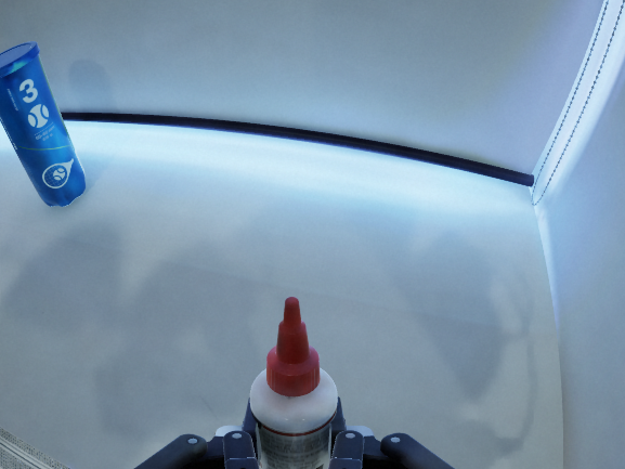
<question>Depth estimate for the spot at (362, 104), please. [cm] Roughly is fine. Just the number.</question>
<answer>44</answer>
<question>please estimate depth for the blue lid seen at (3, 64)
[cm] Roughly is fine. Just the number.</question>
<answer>30</answer>
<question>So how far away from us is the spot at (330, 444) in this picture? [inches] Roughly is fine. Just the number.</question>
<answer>6</answer>
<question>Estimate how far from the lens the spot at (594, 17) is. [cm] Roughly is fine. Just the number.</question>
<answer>28</answer>
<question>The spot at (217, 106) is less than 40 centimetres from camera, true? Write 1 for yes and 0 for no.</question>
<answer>0</answer>
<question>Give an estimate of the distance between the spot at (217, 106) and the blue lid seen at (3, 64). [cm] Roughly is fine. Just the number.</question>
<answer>27</answer>
